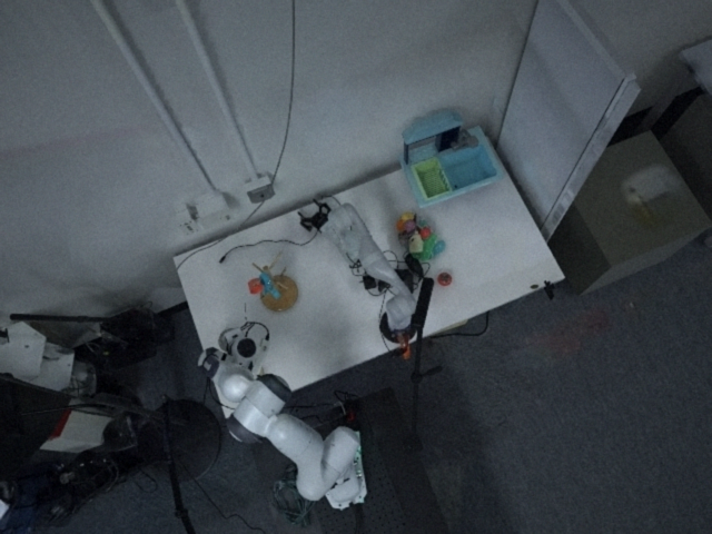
1. The blue toy sink at [476, 170] from the toy dish rack at [428, 165], distance?
Approximately 0.24 m
2. What is the distance between the camera and the surface at [304, 350]?
Approximately 2.56 m
3. Given 6 m, is the surface at [363, 407] nearer the camera than that?
Yes
4. Assess if the surface at [567, 161] is at a larger distance from the camera than the toy dish rack at [428, 165].
No
5. Does the camera see the blue toy sink at [476, 170] at a greater distance than the surface at [364, 460]?
Yes
6. Estimate how far the surface at [567, 161] lies from the surface at [304, 350] in the physical scene.
Approximately 1.29 m
7. how far between the surface at [364, 460] and the surface at [363, 407]
Approximately 0.20 m
8. From where the camera stands, is the surface at [66, 447] or the surface at [576, 398] closer?
The surface at [66, 447]
